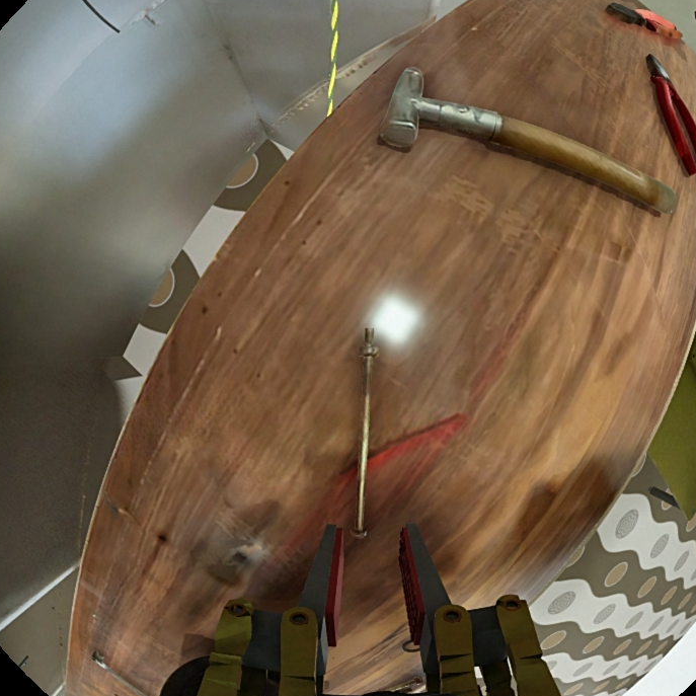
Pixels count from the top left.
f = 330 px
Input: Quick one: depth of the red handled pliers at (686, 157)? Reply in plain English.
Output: The red handled pliers at (686, 157) are at a depth of 14.2 centimeters.
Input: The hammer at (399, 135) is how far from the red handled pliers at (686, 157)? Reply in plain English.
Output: The actual distance between the red handled pliers at (686, 157) and the hammer at (399, 135) is close to 28.1 centimeters.
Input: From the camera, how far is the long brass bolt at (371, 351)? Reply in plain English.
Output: The estimated depth of the long brass bolt at (371, 351) from the camera is 15.9 centimeters.
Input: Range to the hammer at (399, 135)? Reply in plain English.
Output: By my estimate, the hammer at (399, 135) is 15.0 centimeters from the camera.
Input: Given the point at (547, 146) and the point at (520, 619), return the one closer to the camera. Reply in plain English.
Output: Looking at the point at (547, 146) and the point at (520, 619), what sits nearer the lens is the point at (520, 619).
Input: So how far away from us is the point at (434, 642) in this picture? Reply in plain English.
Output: The point at (434, 642) is at a depth of 6.8 centimeters.
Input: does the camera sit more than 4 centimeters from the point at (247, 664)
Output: Yes.
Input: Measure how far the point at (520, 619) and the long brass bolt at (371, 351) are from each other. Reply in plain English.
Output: The vector from the point at (520, 619) to the long brass bolt at (371, 351) has a length of 13.0 centimeters.
